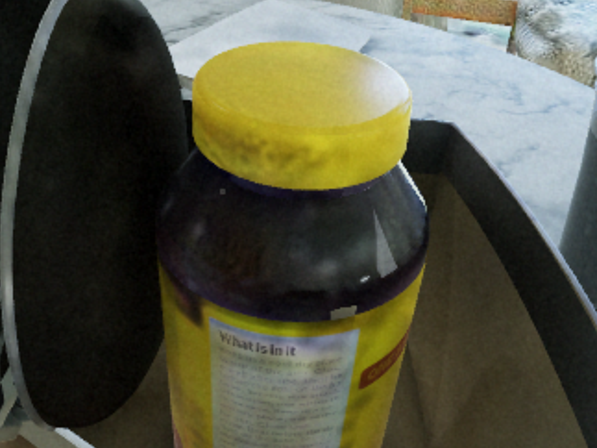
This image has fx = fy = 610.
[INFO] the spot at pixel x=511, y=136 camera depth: 19.0 in
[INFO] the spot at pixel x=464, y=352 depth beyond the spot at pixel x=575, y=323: 2.6 in
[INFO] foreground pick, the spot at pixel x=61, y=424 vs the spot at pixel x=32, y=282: the spot at pixel x=32, y=282
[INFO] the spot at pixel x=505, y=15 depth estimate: 52.6 in
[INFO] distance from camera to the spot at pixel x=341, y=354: 6.2 in
